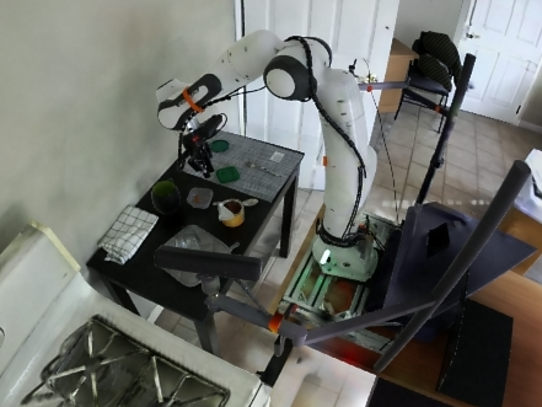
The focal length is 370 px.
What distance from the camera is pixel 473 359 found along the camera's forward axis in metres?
0.980

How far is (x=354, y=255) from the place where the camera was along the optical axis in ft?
3.629

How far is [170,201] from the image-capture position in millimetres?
1298

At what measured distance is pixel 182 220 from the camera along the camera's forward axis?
1343 millimetres

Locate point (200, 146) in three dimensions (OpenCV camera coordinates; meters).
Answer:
(-0.234, -0.195, 1.225)

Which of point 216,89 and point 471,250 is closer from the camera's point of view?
point 471,250

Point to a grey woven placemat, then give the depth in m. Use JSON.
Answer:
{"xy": [240, 151], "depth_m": 1.632}

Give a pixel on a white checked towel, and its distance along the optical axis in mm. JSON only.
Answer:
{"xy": [127, 242], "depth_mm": 1229}

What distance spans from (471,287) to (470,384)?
0.304 metres

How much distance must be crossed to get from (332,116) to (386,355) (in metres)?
0.625

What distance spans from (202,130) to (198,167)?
14.1cm

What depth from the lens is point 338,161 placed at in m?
0.880

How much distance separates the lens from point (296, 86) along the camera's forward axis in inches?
29.73

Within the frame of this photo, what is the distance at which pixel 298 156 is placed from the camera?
161.7 cm

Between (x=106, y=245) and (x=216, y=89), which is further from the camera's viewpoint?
(x=106, y=245)

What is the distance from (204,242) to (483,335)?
1.022m

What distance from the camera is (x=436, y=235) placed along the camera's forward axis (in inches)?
44.34

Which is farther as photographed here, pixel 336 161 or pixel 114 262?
pixel 114 262

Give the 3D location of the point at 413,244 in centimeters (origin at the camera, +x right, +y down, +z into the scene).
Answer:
(46.4, 12.0, 112.9)
